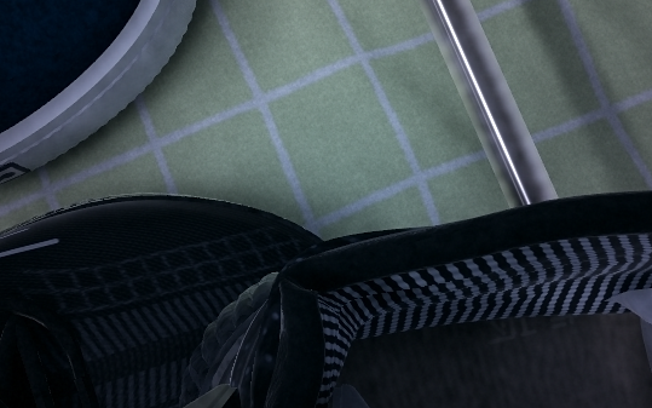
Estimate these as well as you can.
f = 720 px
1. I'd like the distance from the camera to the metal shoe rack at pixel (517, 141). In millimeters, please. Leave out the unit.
176
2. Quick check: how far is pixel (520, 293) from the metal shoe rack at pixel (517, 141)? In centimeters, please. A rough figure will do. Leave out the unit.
6
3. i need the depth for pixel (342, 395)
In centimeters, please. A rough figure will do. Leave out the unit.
9
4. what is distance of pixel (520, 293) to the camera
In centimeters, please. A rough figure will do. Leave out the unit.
13
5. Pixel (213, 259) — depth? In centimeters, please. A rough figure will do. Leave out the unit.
20
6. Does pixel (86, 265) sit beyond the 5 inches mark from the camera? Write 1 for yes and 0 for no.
1
